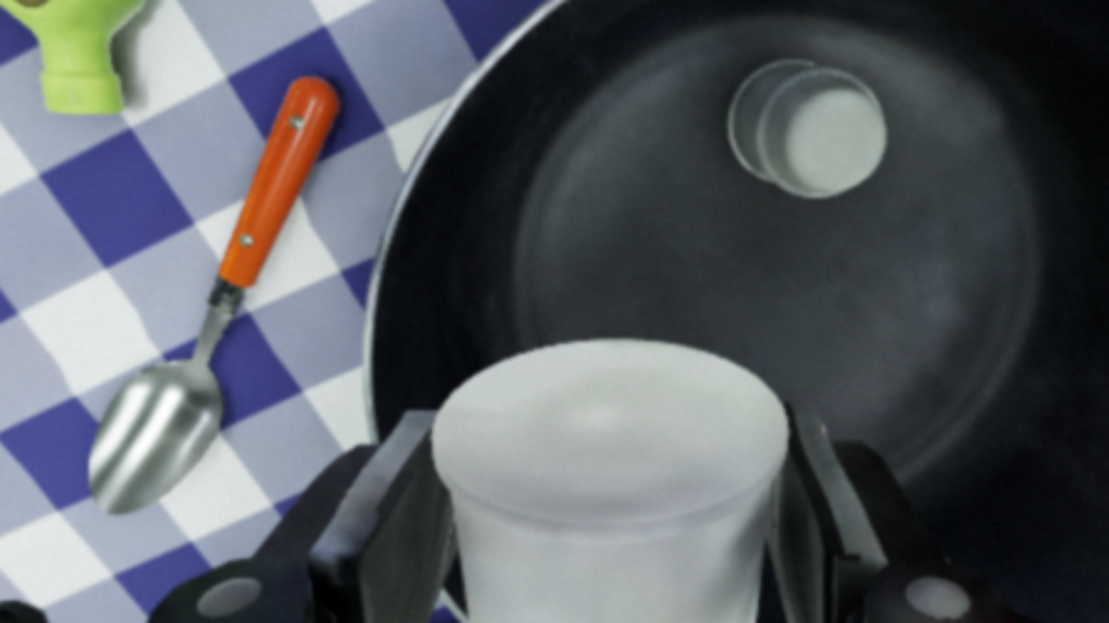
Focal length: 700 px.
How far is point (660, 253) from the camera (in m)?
0.277
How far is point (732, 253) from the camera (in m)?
0.277
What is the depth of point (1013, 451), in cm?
28.2
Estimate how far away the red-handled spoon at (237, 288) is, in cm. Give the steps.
Actual size: about 19.0 cm
Edge pixels: (109, 513), (338, 112)
Size in pixels = sqrt((338 - 109)^2 + (513 - 112)^2) = 462 px
Distance = focal length * actual size / size in pixels = 700 * 19.0 / 462 = 28.8 cm
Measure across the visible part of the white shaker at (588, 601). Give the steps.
Actual size: about 3.6 cm
Edge pixels: (467, 601), (758, 601)
Size in pixels = 758 - 467 = 291 px
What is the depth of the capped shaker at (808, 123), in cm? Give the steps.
Actual size: about 3.8 cm
Edge pixels: (786, 190), (827, 67)
Size in pixels = sqrt((827 - 786)^2 + (190 - 67)^2) = 130 px
Distance = focal length * actual size / size in pixels = 700 * 3.8 / 130 = 20.5 cm
